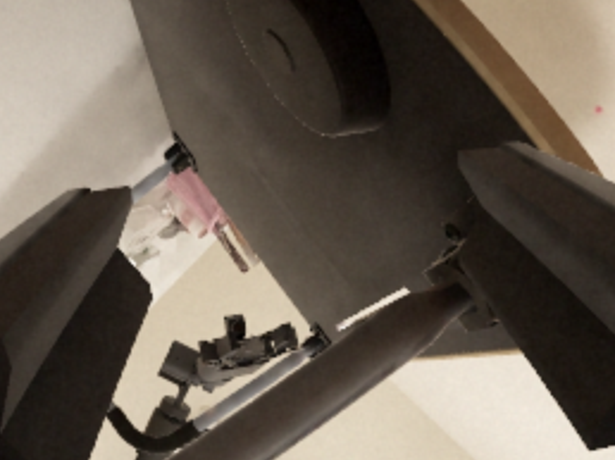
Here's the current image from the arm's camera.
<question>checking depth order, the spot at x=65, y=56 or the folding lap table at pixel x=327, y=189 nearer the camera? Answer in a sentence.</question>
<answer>The folding lap table at pixel x=327, y=189 is nearer the lens.</answer>
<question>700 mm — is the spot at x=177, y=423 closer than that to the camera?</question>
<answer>No</answer>
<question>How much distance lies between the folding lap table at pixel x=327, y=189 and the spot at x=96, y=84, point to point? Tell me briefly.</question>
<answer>Best guess: 291 mm.</answer>
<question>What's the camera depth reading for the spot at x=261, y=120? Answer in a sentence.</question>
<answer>It's roughly 324 mm from the lens.</answer>
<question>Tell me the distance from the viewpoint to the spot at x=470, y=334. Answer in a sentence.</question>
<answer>That's 245 mm.</answer>
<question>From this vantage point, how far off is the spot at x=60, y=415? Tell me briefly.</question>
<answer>About 61 mm from the camera.</answer>
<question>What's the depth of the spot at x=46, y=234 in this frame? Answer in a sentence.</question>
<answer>That's 76 mm.</answer>
